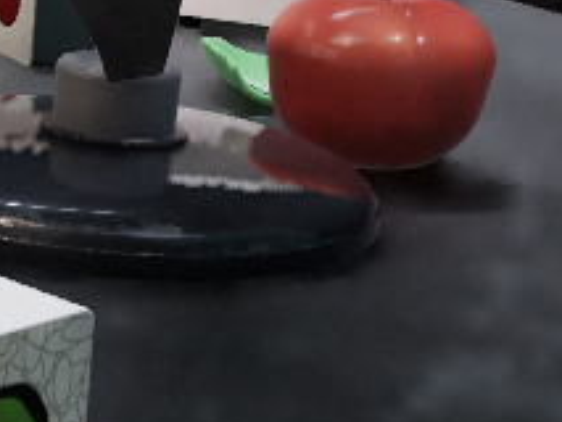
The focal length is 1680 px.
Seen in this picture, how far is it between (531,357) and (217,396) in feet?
0.208

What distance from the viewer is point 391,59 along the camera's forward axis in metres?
0.386

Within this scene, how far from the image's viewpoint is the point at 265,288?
0.311 metres

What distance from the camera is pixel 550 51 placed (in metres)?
0.628

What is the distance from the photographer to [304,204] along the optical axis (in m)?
0.327

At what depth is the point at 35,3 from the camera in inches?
18.95

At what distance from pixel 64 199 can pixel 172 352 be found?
1.92 inches

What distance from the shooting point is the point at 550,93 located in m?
0.543

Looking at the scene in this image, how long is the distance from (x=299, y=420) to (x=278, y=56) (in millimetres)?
164

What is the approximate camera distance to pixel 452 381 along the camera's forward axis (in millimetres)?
275

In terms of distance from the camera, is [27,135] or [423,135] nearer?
[27,135]

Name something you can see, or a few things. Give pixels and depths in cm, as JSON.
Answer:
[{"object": "dark round cookware", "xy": [251, 212], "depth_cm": 31.7}, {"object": "red toy fruit", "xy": [344, 67], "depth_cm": 38.7}, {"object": "green toy vegetable", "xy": [249, 64], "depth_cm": 50.0}]

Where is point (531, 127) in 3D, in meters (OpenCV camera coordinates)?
(0.071, -0.023, 0.486)

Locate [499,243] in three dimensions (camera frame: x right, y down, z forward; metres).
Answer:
(0.046, 0.007, 0.360)

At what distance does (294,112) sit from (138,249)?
0.106m

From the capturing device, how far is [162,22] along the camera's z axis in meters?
0.316

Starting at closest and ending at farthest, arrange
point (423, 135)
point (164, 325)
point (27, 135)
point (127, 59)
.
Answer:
point (164, 325) → point (127, 59) → point (27, 135) → point (423, 135)

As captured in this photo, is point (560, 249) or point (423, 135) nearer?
point (560, 249)
